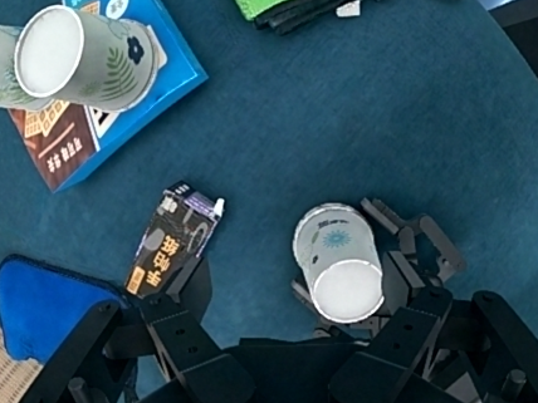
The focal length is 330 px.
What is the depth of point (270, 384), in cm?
7.0
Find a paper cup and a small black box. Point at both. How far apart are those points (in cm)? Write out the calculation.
Paper cup: at (347, 249), depth ≈ 21.2 cm
Small black box: at (180, 234), depth ≈ 25.7 cm
Gap across the image ≈ 12.8 cm
Depth gap = 25.7 - 21.2 = 4.5 cm
Distance = sqrt(gap across the image^2 + depth gap^2) = sqrt(12.8^2 + 4.5^2) = 13.6 cm
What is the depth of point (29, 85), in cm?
12.5
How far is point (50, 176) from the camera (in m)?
0.219
